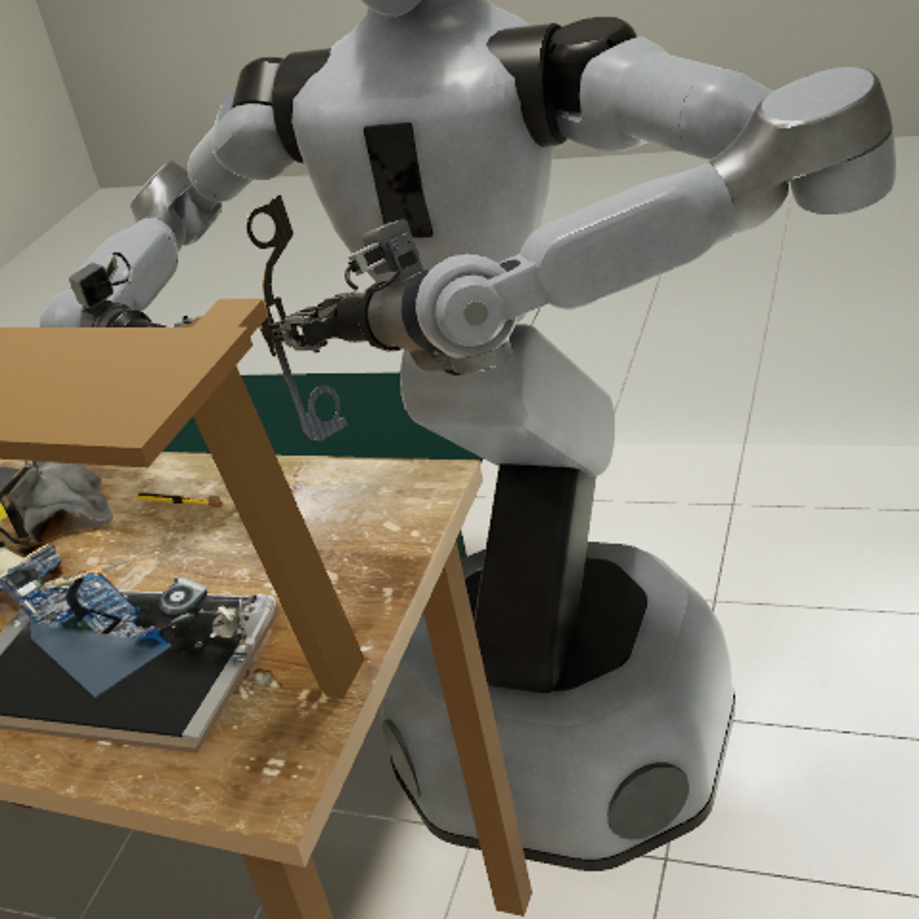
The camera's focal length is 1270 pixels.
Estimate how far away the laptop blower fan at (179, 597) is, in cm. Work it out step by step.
Real size ~ 5.7 cm
Endpoints: (162, 615), (196, 582)
Size in pixels = sqrt((196 - 162)**2 + (615 - 582)**2) = 47 px
Distance from the camera = focal length * real size / size in pixels = 1270 * 5.7 / 47 = 154.0 cm
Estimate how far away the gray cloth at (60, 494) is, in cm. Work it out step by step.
Real size ~ 14.3 cm
Endpoints: (5, 511), (101, 483)
Size in pixels = sqrt((101 - 5)**2 + (511 - 483)**2) = 100 px
Distance from the camera = focal length * real size / size in pixels = 1270 * 14.3 / 100 = 181.6 cm
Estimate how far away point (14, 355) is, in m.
1.133
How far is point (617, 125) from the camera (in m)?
1.351
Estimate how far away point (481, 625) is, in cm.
193.9
